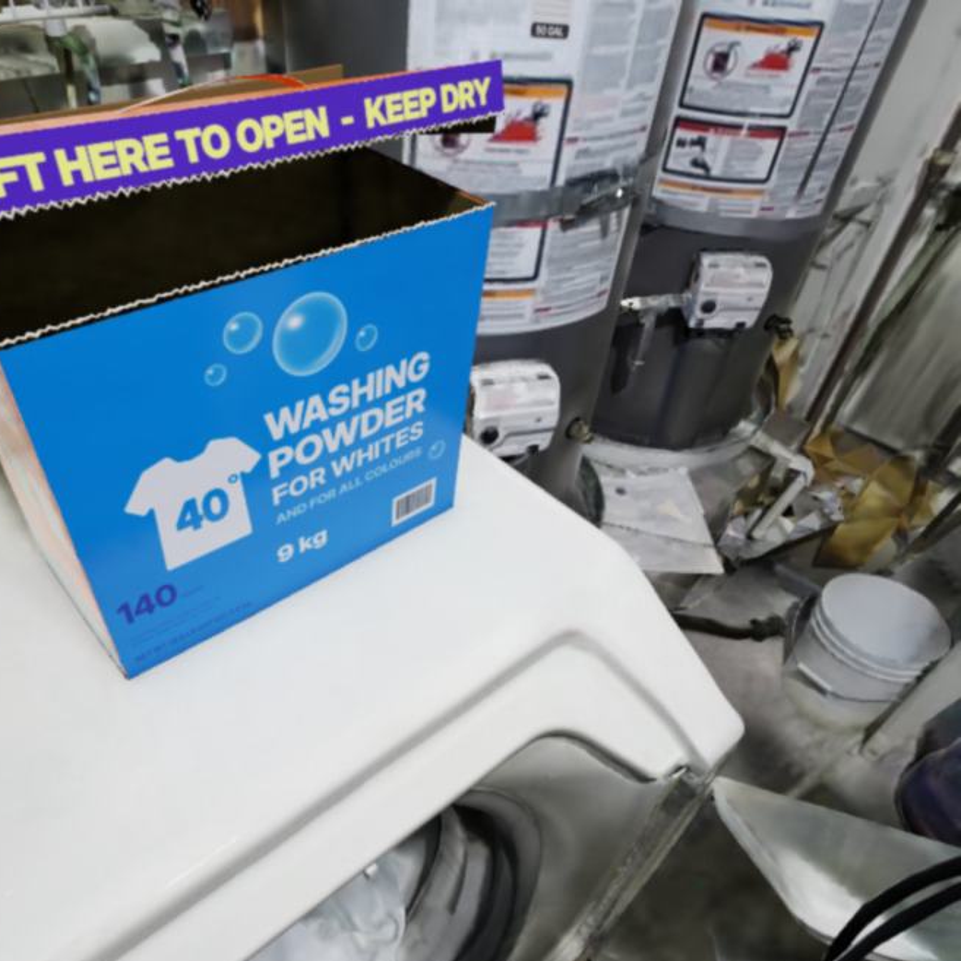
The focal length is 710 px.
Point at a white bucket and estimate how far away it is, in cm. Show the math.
Location: (828, 664)
Endpoints: (795, 707), (913, 589)
Span in the image = √((913 - 795)² + (707 - 589)²) = 167 px
Physical span ≈ 33.8 cm
Distance from the camera = focal length · physical span / span in the image = 710 · 33.8 / 167 = 143.7 cm
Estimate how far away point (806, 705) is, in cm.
153.2
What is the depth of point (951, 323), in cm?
137.1
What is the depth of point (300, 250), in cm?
52.0
